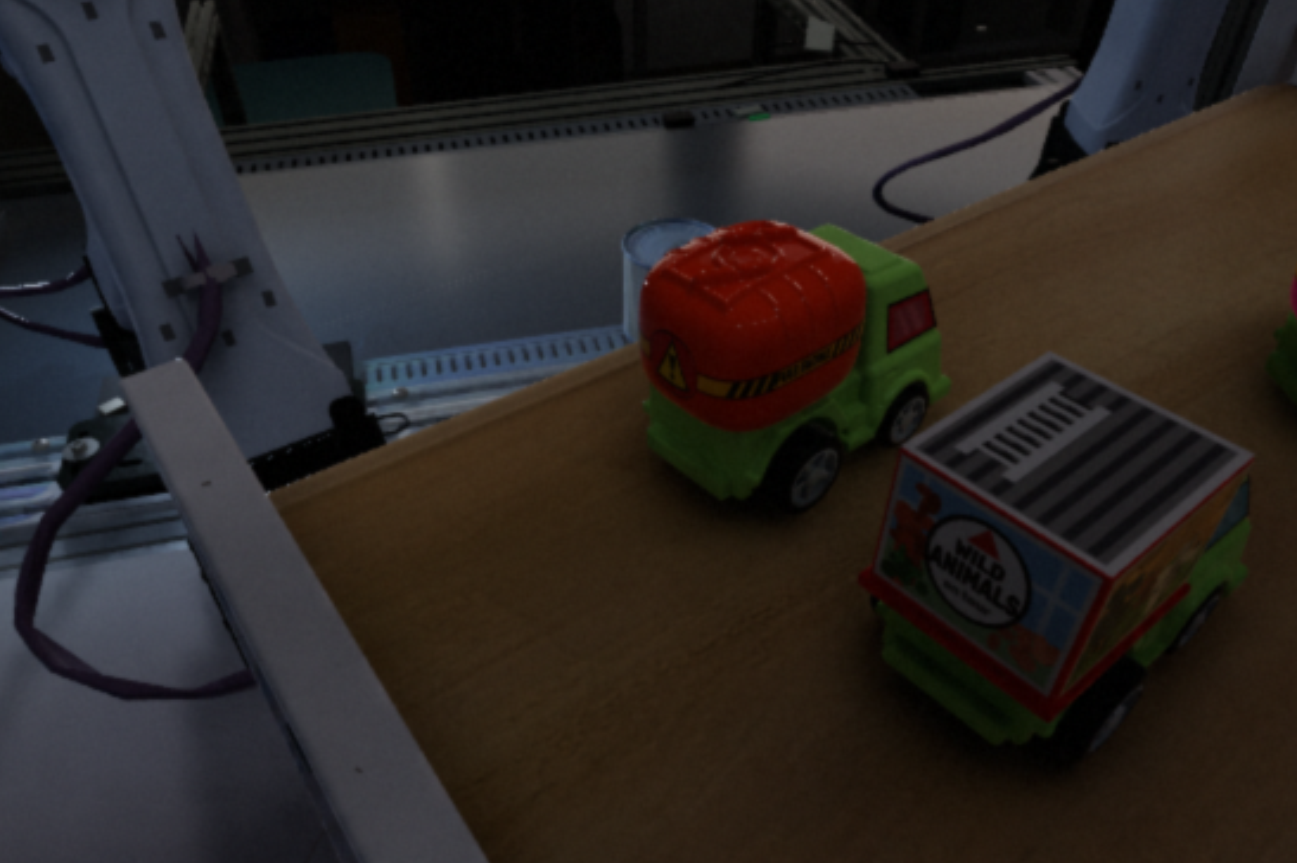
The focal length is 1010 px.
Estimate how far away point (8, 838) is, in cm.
50.0
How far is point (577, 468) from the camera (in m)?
0.165
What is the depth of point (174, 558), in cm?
63.4
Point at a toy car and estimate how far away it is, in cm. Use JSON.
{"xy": [1070, 539], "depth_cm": 9.8}
